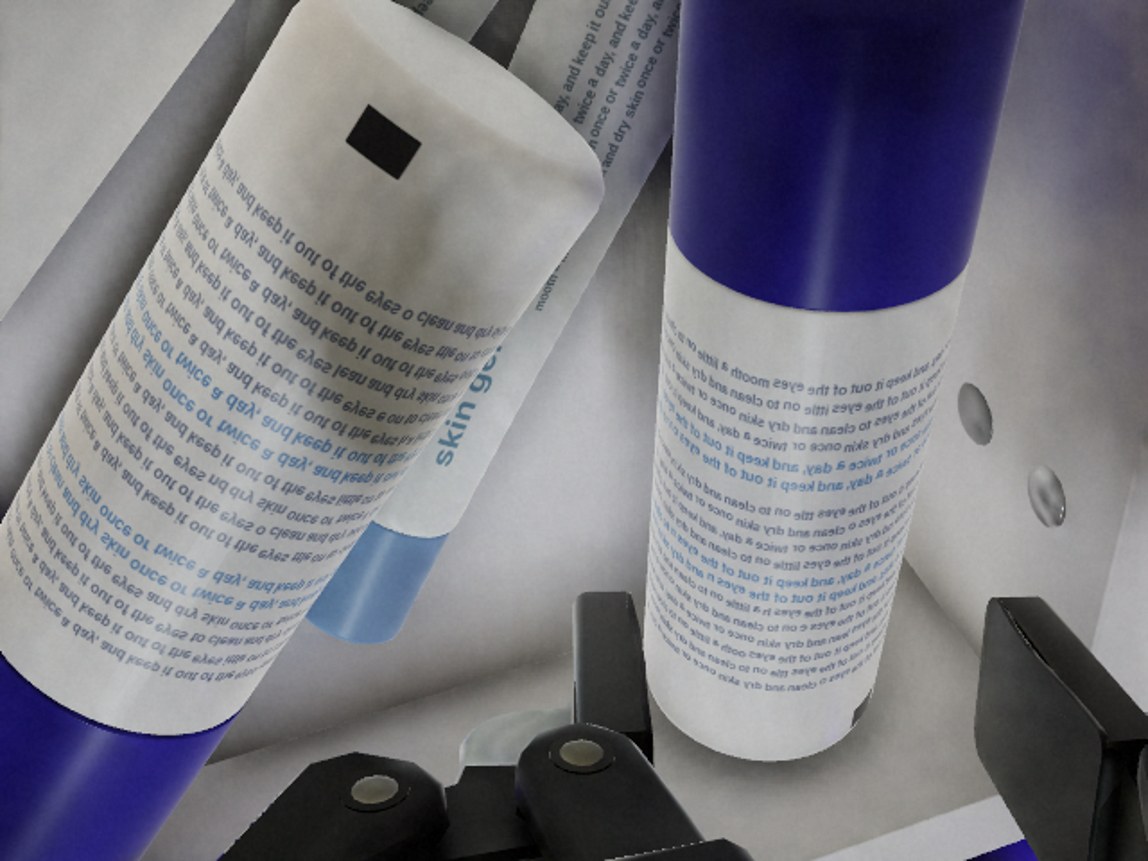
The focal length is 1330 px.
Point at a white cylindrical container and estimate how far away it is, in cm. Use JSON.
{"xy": [191, 426], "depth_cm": 13.6}
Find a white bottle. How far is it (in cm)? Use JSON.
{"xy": [774, 445], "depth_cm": 16.2}
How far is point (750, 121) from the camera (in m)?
0.14
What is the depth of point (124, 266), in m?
0.16
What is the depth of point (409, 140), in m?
0.12
